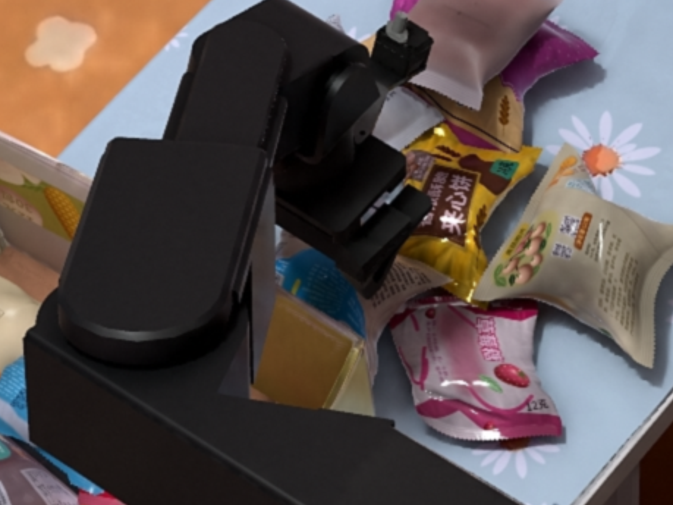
i need the depth for the beige snack bag at column 601, row 276
I need it in m. No need to be exact.
Answer: 2.1
how far is it the beige snack bag at column 601, row 276 to the frosted pink snack pack at column 491, row 22
I need it in m. No need to be exact.
Answer: 0.2
Length of the straight line joining the pink strawberry candy bag at column 475, row 350 and point column 537, row 209, in m? No need to be exact.
Answer: 0.1
Give an estimate of the distance between point column 392, row 353 and point column 56, row 250. I need it in m. No need to be exact.
Answer: 0.2
Is the frosted pink snack pack at column 491, row 22 less than 5m away from where the picture was taken? Return a boolean.
Answer: True
In three-dimensional space, how far apart are point column 286, row 269 and point column 258, row 477, in m? No need to be exact.
Answer: 0.5
Which of point column 487, row 424 and point column 258, row 477 is at the greater distance from the camera?
Answer: point column 487, row 424
